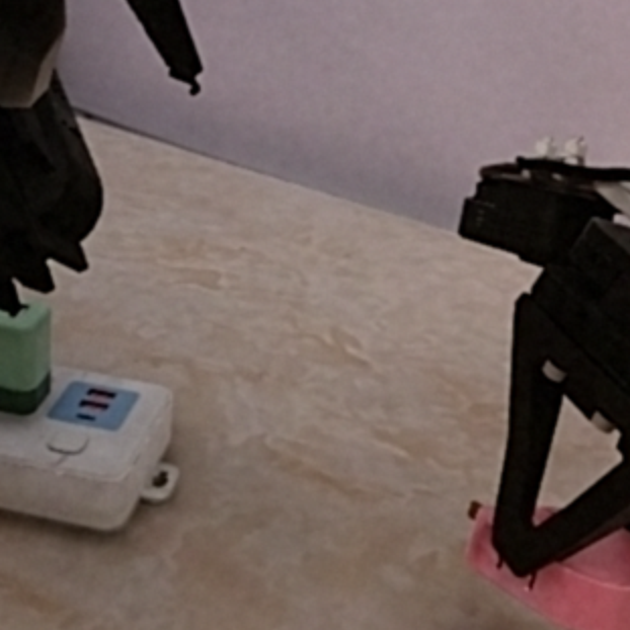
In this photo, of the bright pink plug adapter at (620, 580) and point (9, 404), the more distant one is point (9, 404).
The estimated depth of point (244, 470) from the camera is 52.0 centimeters.
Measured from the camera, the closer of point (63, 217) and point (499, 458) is point (63, 217).
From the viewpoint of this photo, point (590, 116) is 77.4 centimeters away.
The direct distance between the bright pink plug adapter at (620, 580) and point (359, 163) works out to 59.9 centimeters.
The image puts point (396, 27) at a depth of 82.5 centimeters.
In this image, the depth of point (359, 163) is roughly 88.5 centimeters.
